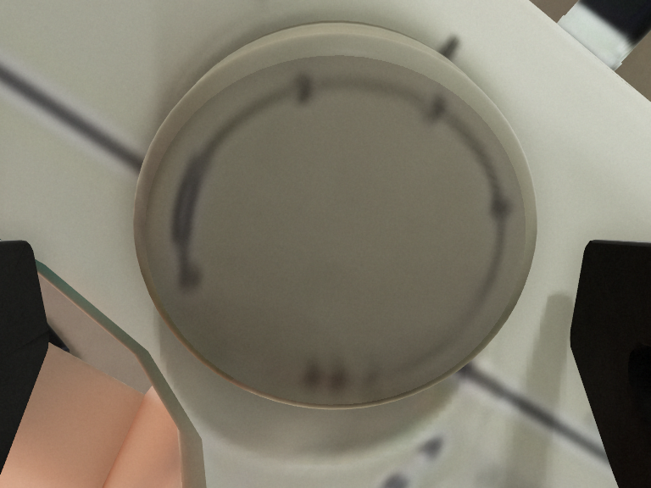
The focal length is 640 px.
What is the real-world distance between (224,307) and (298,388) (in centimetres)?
1.4

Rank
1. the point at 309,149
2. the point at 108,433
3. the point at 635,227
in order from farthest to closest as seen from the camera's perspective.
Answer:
the point at 108,433
the point at 635,227
the point at 309,149

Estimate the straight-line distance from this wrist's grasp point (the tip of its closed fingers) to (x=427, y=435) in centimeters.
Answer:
3.2

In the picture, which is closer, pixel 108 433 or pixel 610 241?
pixel 610 241

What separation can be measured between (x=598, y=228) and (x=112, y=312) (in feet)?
0.21

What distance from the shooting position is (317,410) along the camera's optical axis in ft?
0.30

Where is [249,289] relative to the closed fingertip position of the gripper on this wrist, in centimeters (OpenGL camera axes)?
(-0.6, 0.1, 1.1)

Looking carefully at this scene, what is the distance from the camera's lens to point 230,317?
69 millimetres

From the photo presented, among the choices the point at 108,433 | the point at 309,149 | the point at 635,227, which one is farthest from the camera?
the point at 108,433

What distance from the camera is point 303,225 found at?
0.209ft

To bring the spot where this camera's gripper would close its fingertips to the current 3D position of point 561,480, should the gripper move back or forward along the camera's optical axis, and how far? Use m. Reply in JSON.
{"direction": "forward", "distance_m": 0.019}

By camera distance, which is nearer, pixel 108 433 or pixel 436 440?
pixel 436 440

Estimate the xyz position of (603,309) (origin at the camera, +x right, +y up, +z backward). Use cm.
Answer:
(3.1, -0.7, -7.1)

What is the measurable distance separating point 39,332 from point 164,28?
0.04 meters

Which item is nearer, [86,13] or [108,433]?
[86,13]

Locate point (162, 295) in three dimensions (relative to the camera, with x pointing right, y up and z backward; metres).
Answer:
(-0.018, -0.006, -0.070)

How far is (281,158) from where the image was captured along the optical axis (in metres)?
0.06

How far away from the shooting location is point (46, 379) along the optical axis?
0.23 metres

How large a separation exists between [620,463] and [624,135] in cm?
3.9

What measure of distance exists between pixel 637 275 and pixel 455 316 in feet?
0.06

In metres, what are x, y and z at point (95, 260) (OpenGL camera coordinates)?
(-0.030, -0.002, -0.083)

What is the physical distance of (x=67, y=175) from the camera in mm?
79

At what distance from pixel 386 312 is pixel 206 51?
36 mm

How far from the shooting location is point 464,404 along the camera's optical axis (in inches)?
3.64

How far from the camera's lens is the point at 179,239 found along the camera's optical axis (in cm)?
6.6

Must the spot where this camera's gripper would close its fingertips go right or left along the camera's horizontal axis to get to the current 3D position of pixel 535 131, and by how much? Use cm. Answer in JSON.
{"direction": "right", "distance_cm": 2.7}

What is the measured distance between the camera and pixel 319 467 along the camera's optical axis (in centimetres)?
9.7
